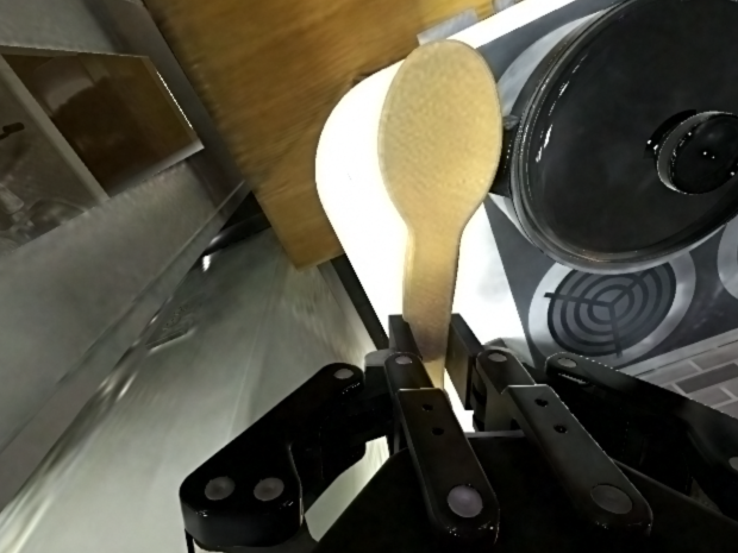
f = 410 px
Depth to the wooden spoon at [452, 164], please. 0.134 m.
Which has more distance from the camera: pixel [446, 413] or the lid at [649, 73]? The lid at [649, 73].
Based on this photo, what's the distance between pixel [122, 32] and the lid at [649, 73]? 0.881 m.
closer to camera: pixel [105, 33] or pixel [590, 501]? Pixel [590, 501].
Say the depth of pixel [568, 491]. 0.075 m.
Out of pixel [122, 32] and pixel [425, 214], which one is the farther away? Pixel [122, 32].
